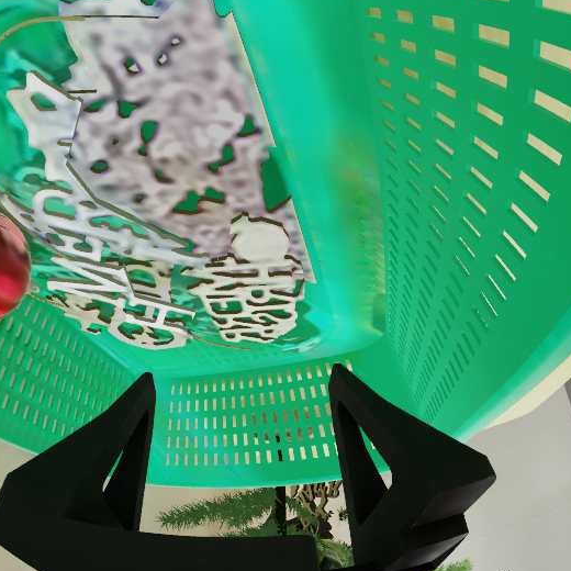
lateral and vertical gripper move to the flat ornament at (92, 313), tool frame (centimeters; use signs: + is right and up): -9, -2
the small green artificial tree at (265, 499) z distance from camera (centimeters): 29
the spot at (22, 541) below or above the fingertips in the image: below
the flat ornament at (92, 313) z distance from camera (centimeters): 21
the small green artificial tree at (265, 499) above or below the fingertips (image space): below
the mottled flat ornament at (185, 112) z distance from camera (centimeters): 11
